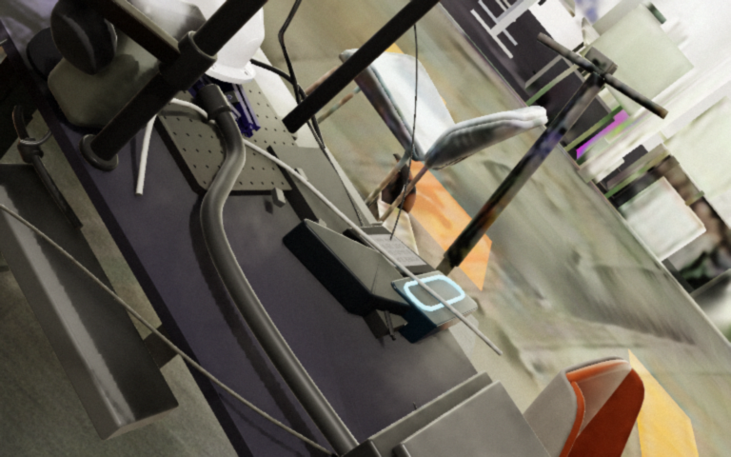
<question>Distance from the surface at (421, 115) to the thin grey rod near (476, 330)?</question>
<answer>157.0 centimetres.</answer>
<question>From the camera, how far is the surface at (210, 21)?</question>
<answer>84.9 centimetres.</answer>
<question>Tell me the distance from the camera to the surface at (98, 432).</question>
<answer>91.5 centimetres.</answer>
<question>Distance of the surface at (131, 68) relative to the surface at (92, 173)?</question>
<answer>12.1 centimetres.</answer>
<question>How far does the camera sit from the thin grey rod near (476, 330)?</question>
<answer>128.8 centimetres.</answer>
